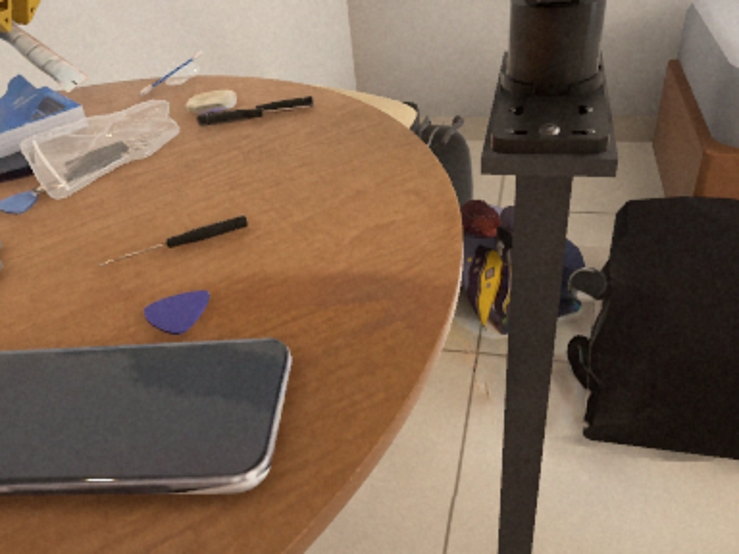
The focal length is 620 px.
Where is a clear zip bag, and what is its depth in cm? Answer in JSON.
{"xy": [145, 133], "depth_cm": 46.4}
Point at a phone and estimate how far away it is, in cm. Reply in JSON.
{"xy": [37, 406], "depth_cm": 24.6}
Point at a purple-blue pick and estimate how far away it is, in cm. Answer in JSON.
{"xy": [166, 320], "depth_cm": 29.1}
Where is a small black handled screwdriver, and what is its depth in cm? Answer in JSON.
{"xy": [191, 237], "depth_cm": 34.5}
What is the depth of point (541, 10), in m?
0.395
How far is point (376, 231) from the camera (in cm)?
33.7
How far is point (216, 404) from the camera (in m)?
0.235
